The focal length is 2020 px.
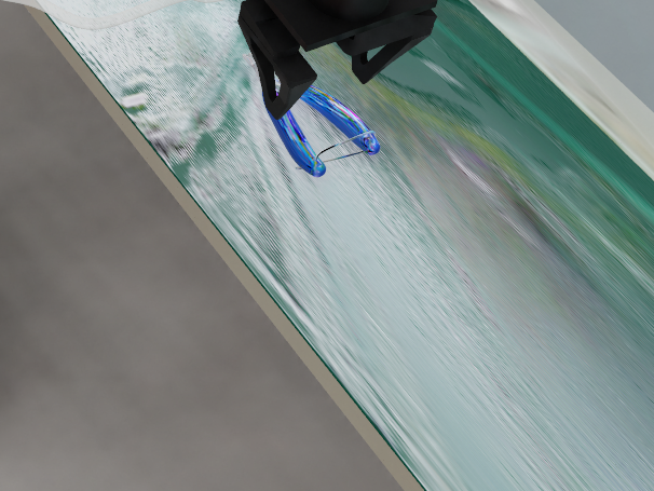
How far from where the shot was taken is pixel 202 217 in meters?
1.335

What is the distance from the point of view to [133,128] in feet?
4.577

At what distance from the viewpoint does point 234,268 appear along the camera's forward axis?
131.2cm

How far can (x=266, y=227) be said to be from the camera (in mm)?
1323

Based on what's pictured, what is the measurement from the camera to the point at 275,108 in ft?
4.385

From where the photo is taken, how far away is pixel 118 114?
4.633 ft

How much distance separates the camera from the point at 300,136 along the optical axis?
54.09 inches

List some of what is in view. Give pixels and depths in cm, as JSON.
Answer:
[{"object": "blue side cutters", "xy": [355, 127], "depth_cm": 138.7}]

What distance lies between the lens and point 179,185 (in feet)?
4.436

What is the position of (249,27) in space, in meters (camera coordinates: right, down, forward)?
(-0.050, -0.140, 1.292)
